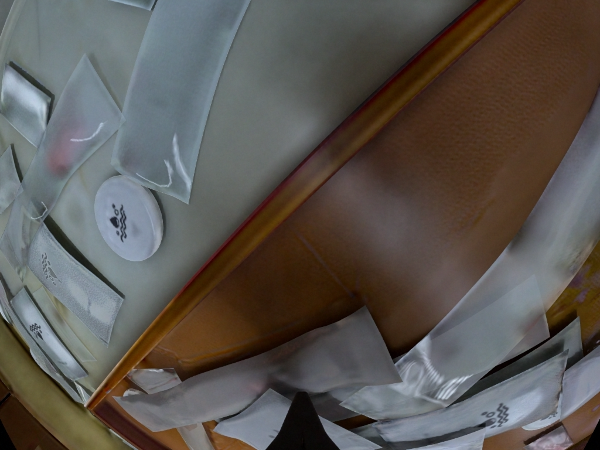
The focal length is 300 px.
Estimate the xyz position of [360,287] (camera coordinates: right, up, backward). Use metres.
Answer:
(0.024, -0.025, -0.115)

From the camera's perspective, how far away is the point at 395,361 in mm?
120

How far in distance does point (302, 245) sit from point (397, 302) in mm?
45

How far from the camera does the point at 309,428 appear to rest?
8.3cm

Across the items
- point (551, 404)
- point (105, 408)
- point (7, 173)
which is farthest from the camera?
point (105, 408)

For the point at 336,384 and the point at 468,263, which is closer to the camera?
the point at 468,263

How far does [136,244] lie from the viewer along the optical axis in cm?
12.4

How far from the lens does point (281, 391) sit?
13.0 cm

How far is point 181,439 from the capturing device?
211mm

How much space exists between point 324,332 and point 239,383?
0.058 metres

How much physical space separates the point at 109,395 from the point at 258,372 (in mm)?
204

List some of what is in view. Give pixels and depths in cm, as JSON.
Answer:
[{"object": "frosted long packet", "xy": [444, 349], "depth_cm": 10.5}, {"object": "round white soap", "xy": [118, 224], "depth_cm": 12.2}, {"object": "flat packet", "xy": [506, 406], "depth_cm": 11.2}, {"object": "long translucent packet", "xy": [147, 119], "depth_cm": 10.6}]

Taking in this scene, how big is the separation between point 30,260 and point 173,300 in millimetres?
162

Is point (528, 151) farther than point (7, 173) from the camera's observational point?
No

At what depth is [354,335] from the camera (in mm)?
116

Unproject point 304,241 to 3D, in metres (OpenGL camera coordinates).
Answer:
(0.002, -0.006, -0.112)

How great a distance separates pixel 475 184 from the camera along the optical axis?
92 mm

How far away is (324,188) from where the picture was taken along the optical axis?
4.09 inches
